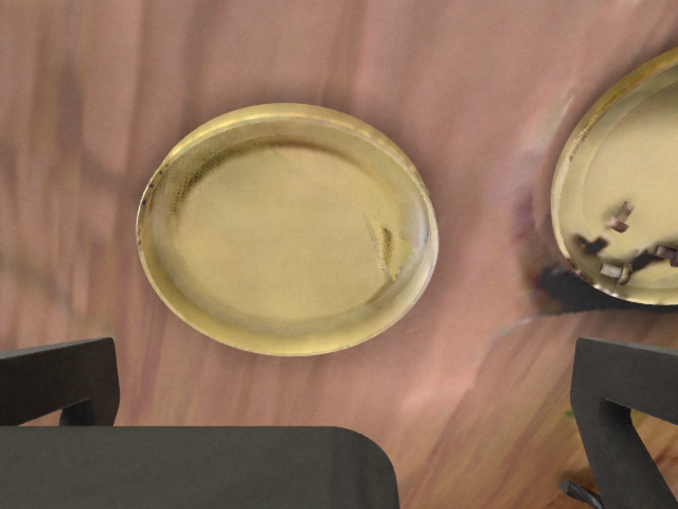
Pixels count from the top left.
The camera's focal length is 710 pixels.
The distance between the lens and the gold tin lid near <239, 242> is 17 cm.
In this image, the depth of point <228, 253> is roughly 17 cm.
Between the small screw near <619, 274> and the black power cable near <588, 499>, the one that comes first in depth is the small screw.
The 3D distance between the gold tin lid near <239, 242> and point <352, 400> comes to 7 cm.
